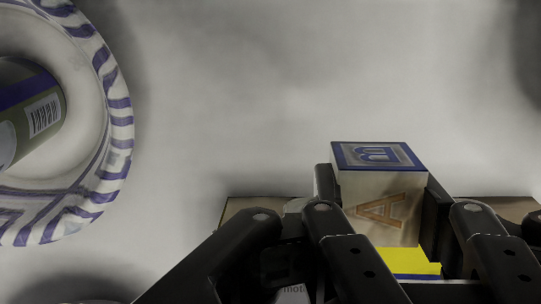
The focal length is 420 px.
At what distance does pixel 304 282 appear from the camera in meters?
0.125

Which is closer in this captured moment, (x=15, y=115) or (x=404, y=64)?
(x=15, y=115)

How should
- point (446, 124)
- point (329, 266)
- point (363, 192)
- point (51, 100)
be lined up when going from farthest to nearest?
point (446, 124) → point (51, 100) → point (363, 192) → point (329, 266)

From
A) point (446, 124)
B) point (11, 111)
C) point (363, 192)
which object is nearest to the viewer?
point (363, 192)

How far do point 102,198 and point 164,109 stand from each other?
0.197ft

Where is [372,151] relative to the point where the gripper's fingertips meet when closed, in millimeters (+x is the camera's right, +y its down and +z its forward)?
(-1, -13, -11)

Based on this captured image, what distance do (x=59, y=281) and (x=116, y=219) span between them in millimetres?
66

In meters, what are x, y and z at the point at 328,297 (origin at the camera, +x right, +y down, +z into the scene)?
(0.014, 0.035, 0.103)

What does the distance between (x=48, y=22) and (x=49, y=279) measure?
17.1 centimetres

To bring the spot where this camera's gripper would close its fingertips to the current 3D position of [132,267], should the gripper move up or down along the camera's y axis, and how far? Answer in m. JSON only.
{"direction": "down", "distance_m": 0.065}

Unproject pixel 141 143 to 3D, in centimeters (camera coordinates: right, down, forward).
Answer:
(-7.6, -0.5, 25.1)

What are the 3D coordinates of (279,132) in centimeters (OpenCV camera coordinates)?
(0.5, -1.2, 24.7)

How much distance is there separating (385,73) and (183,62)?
4.37 inches

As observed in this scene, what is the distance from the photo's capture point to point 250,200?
10.08 inches

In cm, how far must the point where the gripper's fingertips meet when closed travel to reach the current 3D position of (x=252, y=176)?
10.1

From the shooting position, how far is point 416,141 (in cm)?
24.8

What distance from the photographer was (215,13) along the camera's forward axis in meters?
0.224

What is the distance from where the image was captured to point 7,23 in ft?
0.739

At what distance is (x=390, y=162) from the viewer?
0.149 meters

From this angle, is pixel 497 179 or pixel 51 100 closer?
pixel 51 100

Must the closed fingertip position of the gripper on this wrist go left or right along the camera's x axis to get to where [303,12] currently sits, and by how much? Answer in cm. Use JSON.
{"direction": "left", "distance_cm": 2.2}

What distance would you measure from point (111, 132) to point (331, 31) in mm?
126

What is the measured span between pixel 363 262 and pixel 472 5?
0.605 feet

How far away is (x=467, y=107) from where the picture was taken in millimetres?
240

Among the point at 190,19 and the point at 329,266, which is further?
the point at 190,19

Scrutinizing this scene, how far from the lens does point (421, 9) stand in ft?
0.727

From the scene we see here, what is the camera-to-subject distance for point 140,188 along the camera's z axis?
0.857 ft
